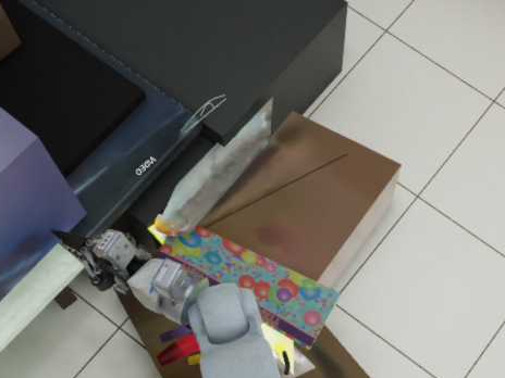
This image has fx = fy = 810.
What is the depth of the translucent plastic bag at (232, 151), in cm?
158.1
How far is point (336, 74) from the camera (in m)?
1.813
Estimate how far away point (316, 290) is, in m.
1.439
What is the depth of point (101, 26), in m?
1.557
